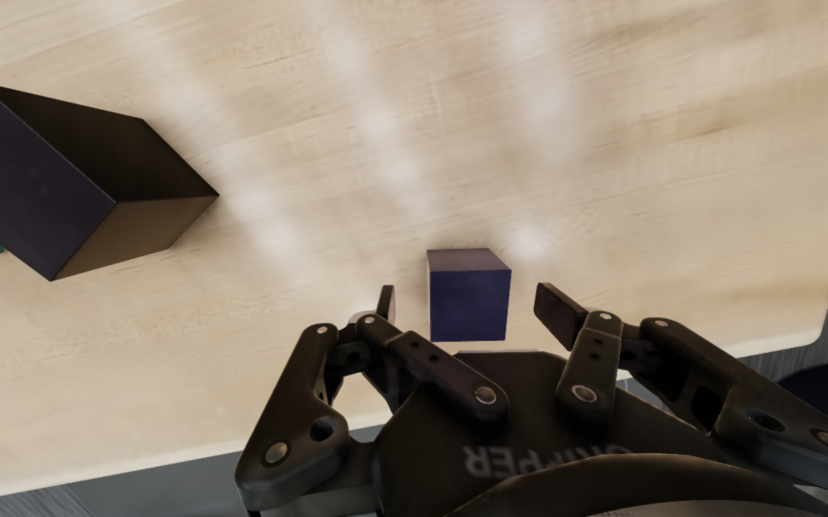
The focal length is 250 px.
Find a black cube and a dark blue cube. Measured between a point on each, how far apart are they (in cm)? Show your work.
Black cube: at (134, 206), depth ~ 13.1 cm
Dark blue cube: at (475, 300), depth ~ 15.5 cm
Difference across the image ~ 19.3 cm
Depth difference = 15.5 - 13.1 = 2.4 cm
Total distance = sqrt(difference across the image**2 + depth difference**2) = sqrt(19.3**2 + 2.4**2) = 19.4 cm
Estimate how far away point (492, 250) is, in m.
0.197
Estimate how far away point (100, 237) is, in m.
0.133
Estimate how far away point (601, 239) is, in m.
0.194
